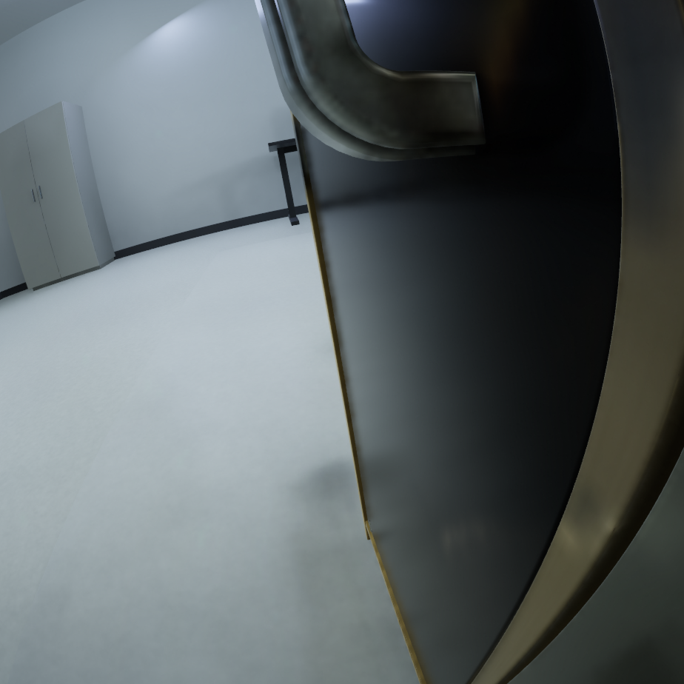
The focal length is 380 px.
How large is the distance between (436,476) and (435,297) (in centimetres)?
6.9

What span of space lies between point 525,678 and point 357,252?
0.586ft

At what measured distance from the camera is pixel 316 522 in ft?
1.61

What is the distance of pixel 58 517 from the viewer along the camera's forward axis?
50.0 centimetres

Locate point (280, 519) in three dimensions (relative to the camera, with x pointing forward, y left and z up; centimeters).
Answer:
(50.1, 8.7, -25.7)

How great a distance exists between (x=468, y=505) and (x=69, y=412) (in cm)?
107.1

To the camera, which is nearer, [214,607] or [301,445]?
[214,607]

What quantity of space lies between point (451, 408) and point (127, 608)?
52.7cm

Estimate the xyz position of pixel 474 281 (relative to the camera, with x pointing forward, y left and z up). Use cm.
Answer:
(7.4, -2.8, 1.2)

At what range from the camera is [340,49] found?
0.04m

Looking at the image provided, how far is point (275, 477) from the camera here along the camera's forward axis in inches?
22.82

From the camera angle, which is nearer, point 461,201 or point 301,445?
point 461,201

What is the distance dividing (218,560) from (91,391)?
753 millimetres

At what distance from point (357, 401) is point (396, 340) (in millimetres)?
152

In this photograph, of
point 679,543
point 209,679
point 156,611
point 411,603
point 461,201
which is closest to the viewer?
point 679,543

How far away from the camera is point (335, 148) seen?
61 millimetres

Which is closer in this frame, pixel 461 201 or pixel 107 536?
pixel 461 201

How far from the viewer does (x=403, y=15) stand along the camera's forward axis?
0.203ft

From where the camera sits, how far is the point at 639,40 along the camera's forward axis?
0.80 inches

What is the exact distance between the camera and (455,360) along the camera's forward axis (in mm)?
93

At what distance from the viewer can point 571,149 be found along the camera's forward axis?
3.8 cm

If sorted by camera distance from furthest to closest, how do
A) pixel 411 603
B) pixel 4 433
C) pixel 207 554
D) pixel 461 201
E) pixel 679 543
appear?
pixel 4 433 > pixel 207 554 > pixel 411 603 > pixel 461 201 > pixel 679 543

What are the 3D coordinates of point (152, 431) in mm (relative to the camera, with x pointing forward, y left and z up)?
(728, 406, -196)
